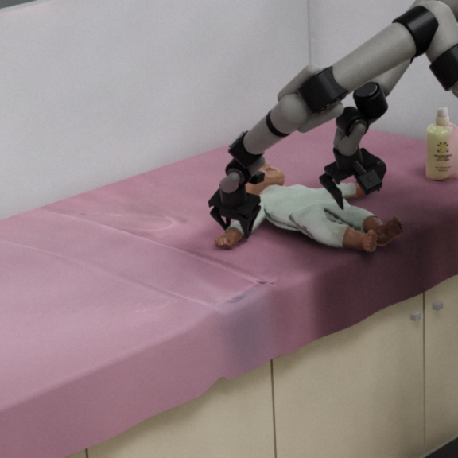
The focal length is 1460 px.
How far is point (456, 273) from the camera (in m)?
3.42
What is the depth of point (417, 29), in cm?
287.1
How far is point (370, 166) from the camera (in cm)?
318.2
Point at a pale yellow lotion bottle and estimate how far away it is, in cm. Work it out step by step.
Location: (448, 139)
Endpoints: (442, 108), (442, 181)
Size in the image = 181 - 108 = 73 px
True size: about 17.9 cm
Distance from the camera = focal length * true size / size in the image = 1460 * 17.9 / 73 = 358.0 cm
